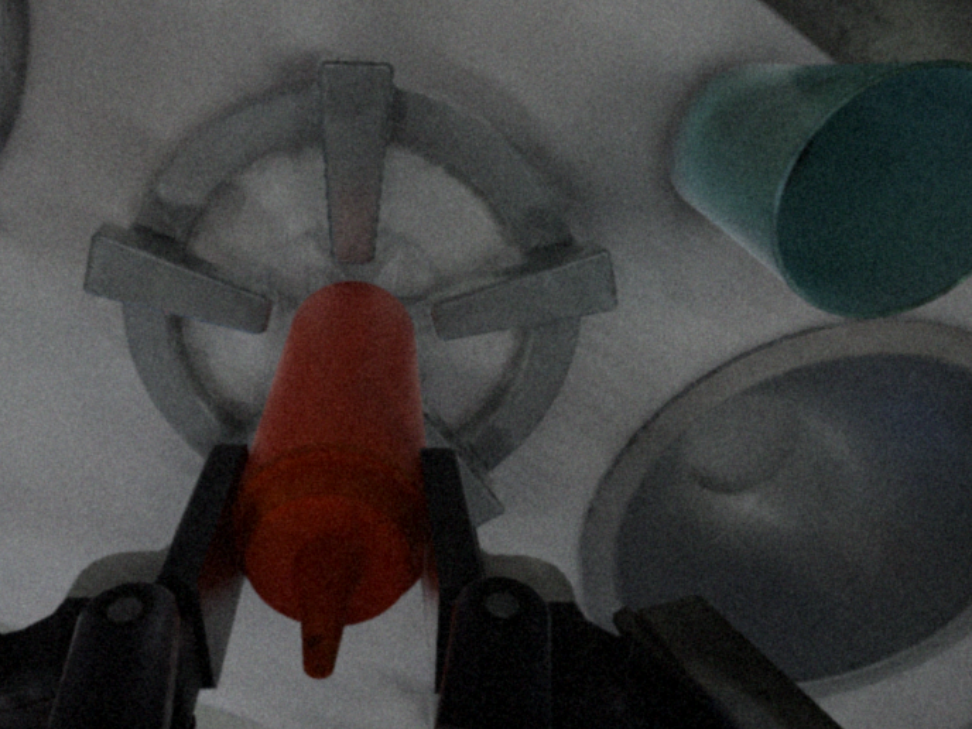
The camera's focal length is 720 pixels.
1. How far left/right must the TCP travel to sit in line with the teal container located at 893,211? Report lengths in m. Leave out the unit. Positive means left.
-0.123
2. Left or right of the gripper: the grey sink bowl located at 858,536?
right
3. Given the gripper's current pointing direction, how far ahead of the fingertips is the grey sink bowl? Report lengths in m. Leave out the unit.
0.129
